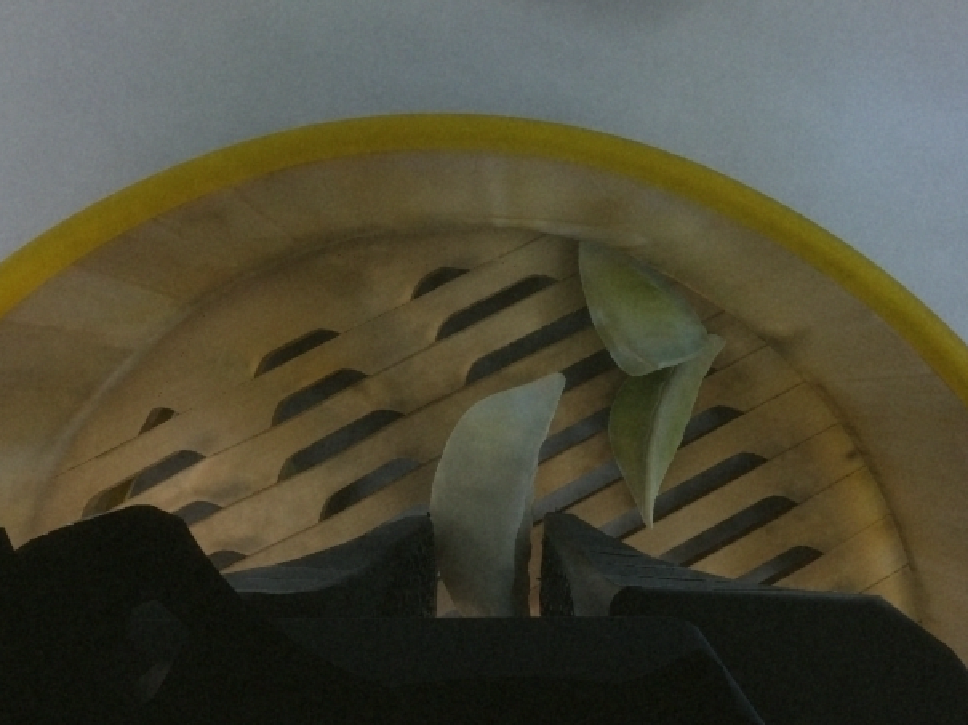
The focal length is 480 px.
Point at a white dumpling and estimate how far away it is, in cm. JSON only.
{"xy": [487, 437], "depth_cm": 9.1}
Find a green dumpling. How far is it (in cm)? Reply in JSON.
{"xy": [653, 311], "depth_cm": 11.5}
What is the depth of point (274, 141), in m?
0.091
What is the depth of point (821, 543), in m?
0.131
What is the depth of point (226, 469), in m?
0.131
